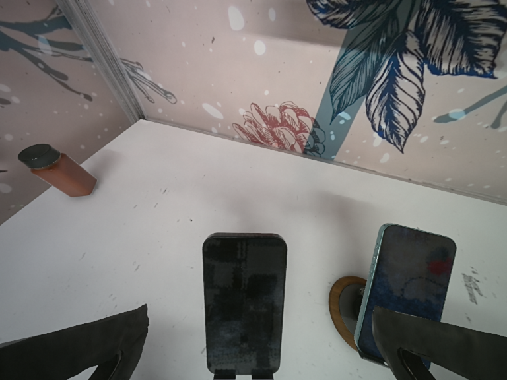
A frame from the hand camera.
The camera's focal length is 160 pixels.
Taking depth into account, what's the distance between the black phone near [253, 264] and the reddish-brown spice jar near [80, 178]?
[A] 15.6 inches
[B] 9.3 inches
[A]

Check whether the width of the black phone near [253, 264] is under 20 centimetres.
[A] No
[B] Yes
[B]

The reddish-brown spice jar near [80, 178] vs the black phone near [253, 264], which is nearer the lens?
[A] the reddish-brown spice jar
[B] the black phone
[B]

